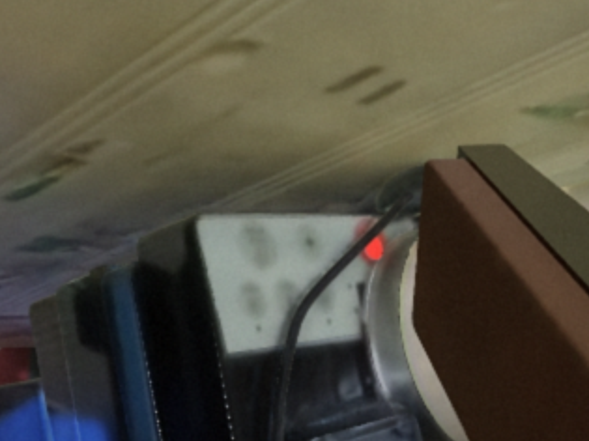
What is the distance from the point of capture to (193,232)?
1.785 feet

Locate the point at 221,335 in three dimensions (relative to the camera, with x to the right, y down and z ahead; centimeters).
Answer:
(-4.0, 6.3, 53.6)

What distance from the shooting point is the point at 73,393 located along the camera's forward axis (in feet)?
2.039

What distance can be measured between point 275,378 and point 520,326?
50.5 centimetres

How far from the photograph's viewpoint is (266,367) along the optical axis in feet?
1.818

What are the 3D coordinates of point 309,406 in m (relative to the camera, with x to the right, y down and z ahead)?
(0.008, 0.107, 0.570)

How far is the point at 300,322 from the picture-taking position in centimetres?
56.3

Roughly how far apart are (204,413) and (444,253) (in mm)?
476

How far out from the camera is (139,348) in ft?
1.859

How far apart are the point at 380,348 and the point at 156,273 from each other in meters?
0.147

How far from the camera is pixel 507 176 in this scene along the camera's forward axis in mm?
75

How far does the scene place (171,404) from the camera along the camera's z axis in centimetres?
55.6

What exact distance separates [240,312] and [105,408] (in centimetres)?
11.8

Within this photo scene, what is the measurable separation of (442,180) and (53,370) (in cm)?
60.3

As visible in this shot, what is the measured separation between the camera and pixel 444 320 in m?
0.076

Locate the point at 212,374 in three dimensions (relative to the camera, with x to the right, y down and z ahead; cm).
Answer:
(-4.4, 8.4, 53.3)

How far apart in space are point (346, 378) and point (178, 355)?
109mm

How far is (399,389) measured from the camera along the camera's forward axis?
607 mm
